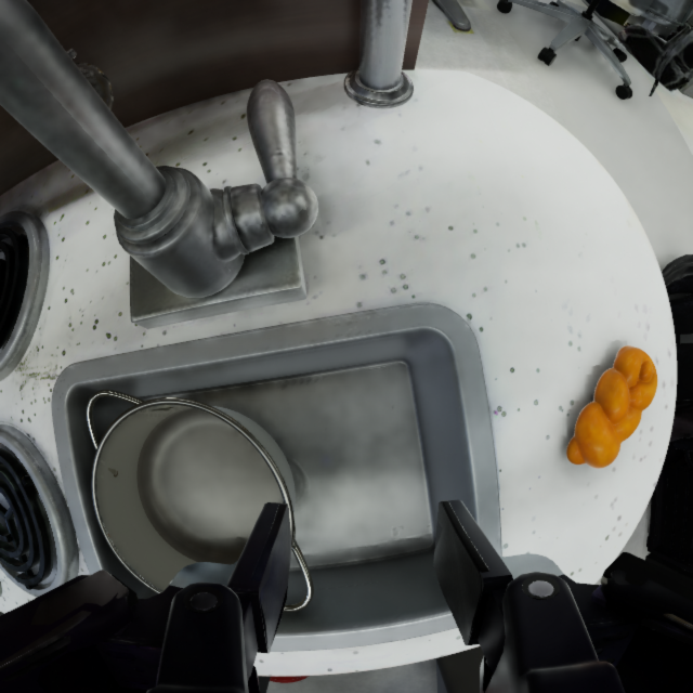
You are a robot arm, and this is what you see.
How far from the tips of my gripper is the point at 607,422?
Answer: About 5.6 inches straight-line.
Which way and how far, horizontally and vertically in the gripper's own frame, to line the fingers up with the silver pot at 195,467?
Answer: Shift 4.4 inches to the left and 1.5 inches down.
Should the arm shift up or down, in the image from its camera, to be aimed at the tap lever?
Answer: Needs to go up.
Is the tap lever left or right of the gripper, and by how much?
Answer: Something like 1.0 inches to the left.
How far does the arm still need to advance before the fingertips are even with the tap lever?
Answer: Approx. 1.4 inches.
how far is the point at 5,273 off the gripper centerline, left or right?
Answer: Roughly 9.5 inches to the left.
